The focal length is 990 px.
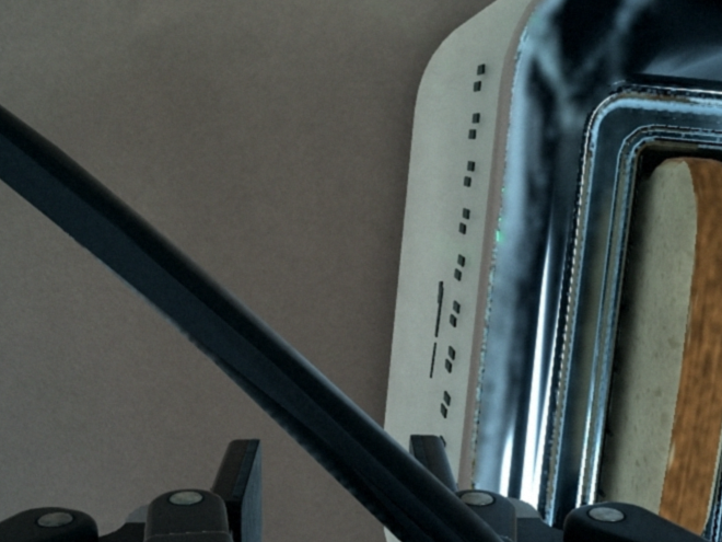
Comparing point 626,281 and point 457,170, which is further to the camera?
point 457,170

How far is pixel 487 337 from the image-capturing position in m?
0.260

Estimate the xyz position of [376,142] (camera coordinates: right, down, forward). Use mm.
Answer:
(7, -55, 425)

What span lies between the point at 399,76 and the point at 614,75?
18.7 cm

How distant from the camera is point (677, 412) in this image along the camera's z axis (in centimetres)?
22.7

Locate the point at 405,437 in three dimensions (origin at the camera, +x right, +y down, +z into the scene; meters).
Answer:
(0.016, 0.060, 0.356)

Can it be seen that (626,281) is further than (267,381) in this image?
Yes

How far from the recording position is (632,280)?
26.1 cm

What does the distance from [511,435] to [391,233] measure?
7.29 inches

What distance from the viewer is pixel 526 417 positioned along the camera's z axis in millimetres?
255

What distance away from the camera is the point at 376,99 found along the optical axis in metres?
0.422

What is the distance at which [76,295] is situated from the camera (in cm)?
42.3

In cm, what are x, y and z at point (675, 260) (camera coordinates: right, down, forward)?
(7.3, -0.3, 23.0)

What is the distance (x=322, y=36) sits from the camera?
417 mm

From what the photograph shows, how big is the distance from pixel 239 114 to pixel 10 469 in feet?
0.603

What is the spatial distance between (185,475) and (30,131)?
0.362 meters

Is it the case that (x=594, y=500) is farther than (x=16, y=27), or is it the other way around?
(x=16, y=27)

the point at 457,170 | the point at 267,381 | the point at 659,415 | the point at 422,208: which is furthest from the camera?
the point at 422,208

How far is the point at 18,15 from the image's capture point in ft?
1.329

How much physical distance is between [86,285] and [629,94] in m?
0.261

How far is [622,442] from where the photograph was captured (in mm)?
257

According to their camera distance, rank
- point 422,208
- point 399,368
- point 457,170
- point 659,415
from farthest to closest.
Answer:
point 399,368, point 422,208, point 457,170, point 659,415

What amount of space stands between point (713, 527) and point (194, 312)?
0.217m
